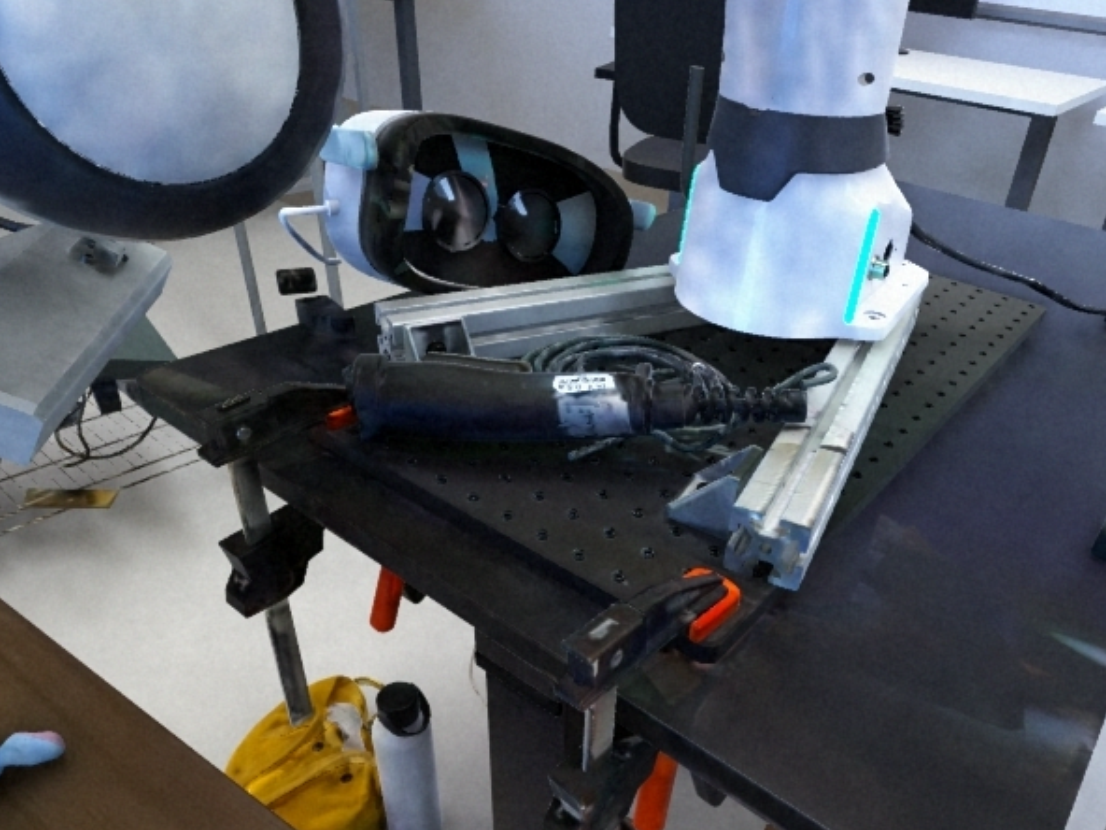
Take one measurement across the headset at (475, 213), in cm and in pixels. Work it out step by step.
Real span ≈ 22.2 cm
Endpoints: (325, 167), (627, 260)
Span in pixels = sqrt((627 - 325)^2 + (260 - 167)^2) = 316 px
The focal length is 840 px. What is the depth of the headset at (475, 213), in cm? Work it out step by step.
Distance = focal length * real span / span in pixels = 840 * 22.2 / 316 = 59.0 cm
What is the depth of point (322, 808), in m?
1.06
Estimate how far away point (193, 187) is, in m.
0.20
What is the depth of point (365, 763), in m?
1.11
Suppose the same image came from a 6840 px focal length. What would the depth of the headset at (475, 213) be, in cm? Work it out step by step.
Distance = focal length * real span / span in pixels = 6840 * 22.2 / 316 = 480.5 cm
